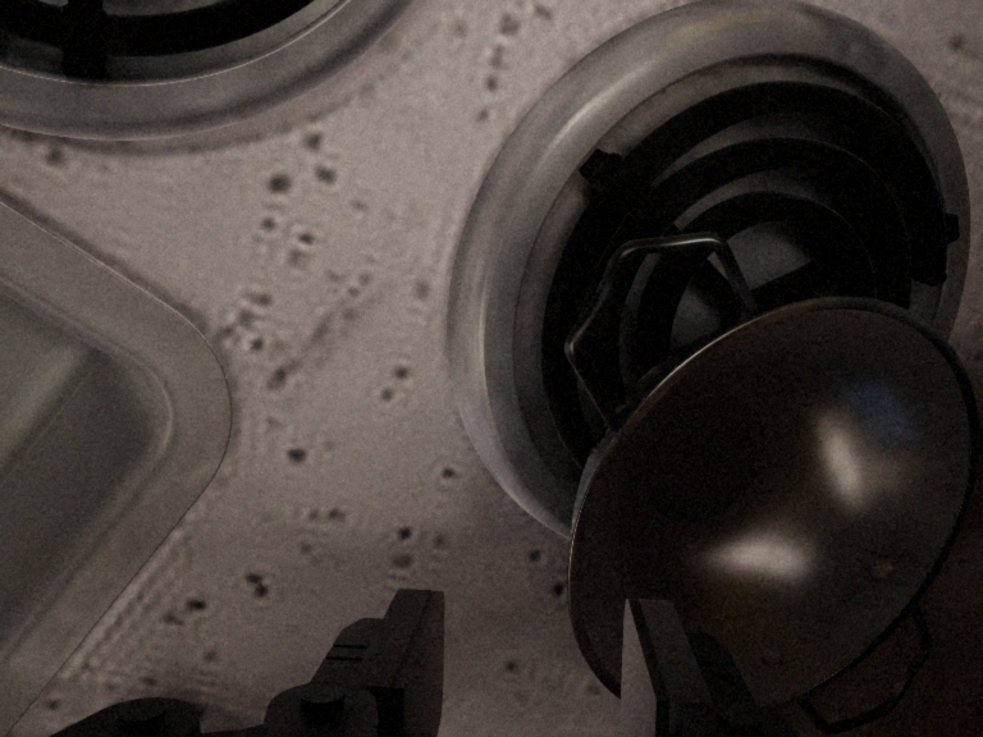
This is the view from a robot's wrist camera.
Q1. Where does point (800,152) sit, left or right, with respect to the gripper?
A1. right

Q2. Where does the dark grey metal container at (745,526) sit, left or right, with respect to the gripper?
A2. right

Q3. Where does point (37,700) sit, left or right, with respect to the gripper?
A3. left

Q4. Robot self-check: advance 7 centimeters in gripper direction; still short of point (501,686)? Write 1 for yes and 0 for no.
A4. 1

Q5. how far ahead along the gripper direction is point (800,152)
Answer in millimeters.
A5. 73 millimeters

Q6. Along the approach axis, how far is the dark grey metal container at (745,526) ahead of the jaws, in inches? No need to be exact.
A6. 4 inches

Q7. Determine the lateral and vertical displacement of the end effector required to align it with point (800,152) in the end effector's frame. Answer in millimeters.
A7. right: 54 millimeters, up: 83 millimeters

